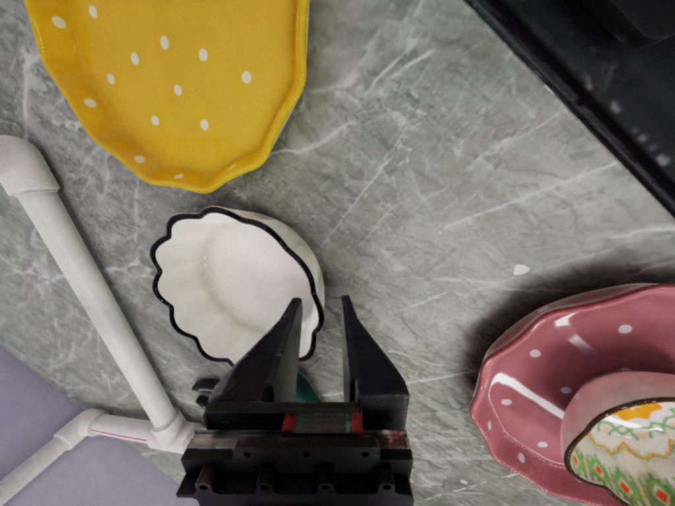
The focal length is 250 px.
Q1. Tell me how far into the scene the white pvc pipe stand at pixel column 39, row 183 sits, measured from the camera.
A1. Approximately 22.3 centimetres.

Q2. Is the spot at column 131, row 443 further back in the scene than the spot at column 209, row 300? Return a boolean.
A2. True

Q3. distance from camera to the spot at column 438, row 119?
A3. I'd estimate 14.8 centimetres.

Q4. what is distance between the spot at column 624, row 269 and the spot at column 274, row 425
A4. I get 21.9 centimetres.

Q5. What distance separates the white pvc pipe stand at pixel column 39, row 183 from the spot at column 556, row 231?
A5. The distance is about 41.7 centimetres.

